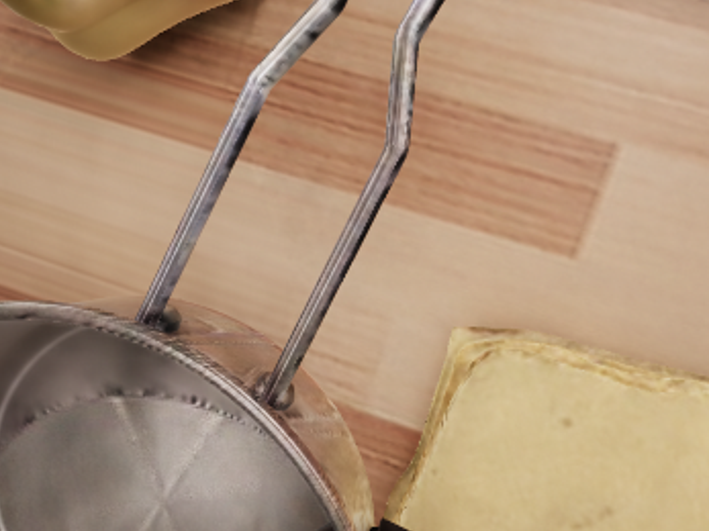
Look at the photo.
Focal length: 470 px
<question>How far into the scene is pixel (327, 454), counting from the camera in inches? Reply in plain English.</question>
<answer>Estimated at 2.9in.</answer>
<question>How far into the scene is pixel (146, 403), counting from the camera in inches? Reply in plain English.</question>
<answer>Estimated at 3.9in.</answer>
<question>How far into the scene is pixel (495, 480), counting from the camera in inches? Reply in plain English.</question>
<answer>Estimated at 5.1in.</answer>
<question>How far into the scene is pixel (268, 485), counting from the camera in inches? Reply in plain English.</question>
<answer>Estimated at 3.9in.</answer>
